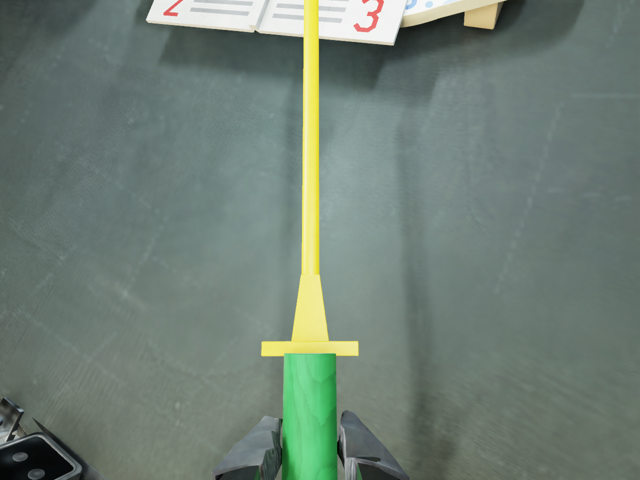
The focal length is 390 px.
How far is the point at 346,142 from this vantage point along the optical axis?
0.247 meters

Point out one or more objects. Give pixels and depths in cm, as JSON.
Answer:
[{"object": "toy blade", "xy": [315, 419], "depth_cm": 12.7}]

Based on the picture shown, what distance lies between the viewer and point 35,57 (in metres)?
0.353

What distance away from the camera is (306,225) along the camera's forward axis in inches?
5.91

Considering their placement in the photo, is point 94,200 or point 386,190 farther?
point 94,200

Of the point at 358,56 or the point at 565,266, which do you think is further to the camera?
the point at 358,56

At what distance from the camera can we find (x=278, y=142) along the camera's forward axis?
0.856 feet

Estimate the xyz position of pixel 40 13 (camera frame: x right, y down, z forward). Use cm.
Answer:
(-25.8, -20.9, 36.4)

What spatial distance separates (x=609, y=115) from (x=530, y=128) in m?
0.037

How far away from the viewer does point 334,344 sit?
0.138 meters

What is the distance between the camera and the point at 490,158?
0.719ft

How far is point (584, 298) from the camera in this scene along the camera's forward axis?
192 millimetres

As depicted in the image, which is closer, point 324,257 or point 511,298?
point 511,298

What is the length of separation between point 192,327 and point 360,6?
21.4 centimetres

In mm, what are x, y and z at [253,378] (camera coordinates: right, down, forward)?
(-39, 82, 232)

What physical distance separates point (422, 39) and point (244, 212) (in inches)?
6.17

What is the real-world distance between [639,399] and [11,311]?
0.396 metres

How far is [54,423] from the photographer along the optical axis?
26.6 cm
